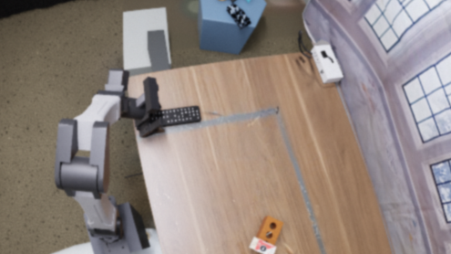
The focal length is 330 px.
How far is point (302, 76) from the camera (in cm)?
115.2
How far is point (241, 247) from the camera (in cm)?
90.9
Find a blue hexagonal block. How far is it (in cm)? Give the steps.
Location: (233, 40)
Edge pixels: (198, 10), (259, 18)
Size in the image = sqrt((259 - 198)**2 + (18 - 10)**2) = 62 px
Physical size ~ 35.8 cm
Distance from the camera = focal length * physical size / size in the image = 330 * 35.8 / 62 = 190.5 cm
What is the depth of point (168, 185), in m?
0.916
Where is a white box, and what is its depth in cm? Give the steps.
Location: (323, 52)
Edge pixels: (320, 45), (334, 82)
Size in the image = sqrt((334 - 320)**2 + (82 - 45)**2) = 40 px
Physical size ~ 14.8 cm
Distance from the camera = focal length * physical size / size in the image = 330 * 14.8 / 40 = 122.1 cm
